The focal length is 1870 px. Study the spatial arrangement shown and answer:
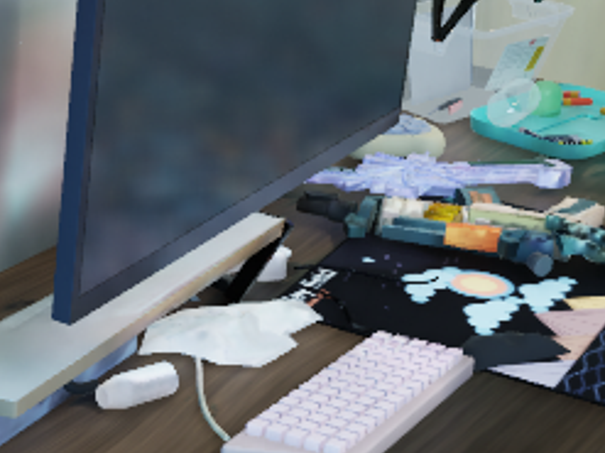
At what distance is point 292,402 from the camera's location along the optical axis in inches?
59.00

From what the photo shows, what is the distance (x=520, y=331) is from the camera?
68.36 inches

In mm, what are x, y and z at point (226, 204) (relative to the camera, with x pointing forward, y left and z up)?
(1504, 61, 18)

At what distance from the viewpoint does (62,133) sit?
1825mm

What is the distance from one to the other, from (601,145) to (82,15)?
113.9cm

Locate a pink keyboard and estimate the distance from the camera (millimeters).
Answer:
[331, 427], 1470 millimeters

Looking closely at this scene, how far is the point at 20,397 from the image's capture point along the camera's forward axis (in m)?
1.334

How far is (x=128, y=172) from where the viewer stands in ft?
4.366

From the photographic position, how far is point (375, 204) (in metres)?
1.938

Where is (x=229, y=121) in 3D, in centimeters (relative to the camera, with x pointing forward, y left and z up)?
(146.6, 5.8, 8.3)

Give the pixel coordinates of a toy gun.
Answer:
[483,214]

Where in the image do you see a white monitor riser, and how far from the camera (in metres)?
[50,351], 1.411 metres

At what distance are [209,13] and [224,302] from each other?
16.92 inches

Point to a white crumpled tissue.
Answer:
[204,326]

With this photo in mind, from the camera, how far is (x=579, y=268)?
1901 mm

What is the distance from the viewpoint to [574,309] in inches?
70.77
